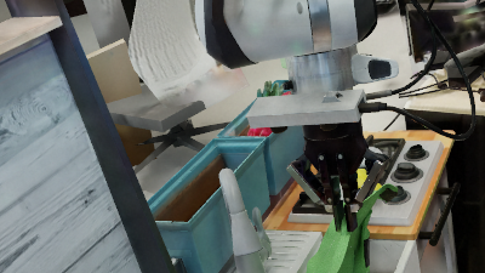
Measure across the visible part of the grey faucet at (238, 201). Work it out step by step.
True size ≈ 11.3 cm
Endpoints: (232, 171), (249, 254)
Size in the image = √((249 − 232)² + (254 − 171)²) = 85 px
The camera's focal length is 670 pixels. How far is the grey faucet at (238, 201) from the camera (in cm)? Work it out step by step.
Depth = focal length × true size / size in the image = 670 × 11.3 / 85 = 89.1 cm
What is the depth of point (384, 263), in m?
1.123
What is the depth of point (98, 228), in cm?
74.8
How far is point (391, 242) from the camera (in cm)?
109.5
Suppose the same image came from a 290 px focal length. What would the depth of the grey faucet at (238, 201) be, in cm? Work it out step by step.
Depth = focal length × true size / size in the image = 290 × 11.3 / 85 = 38.6 cm
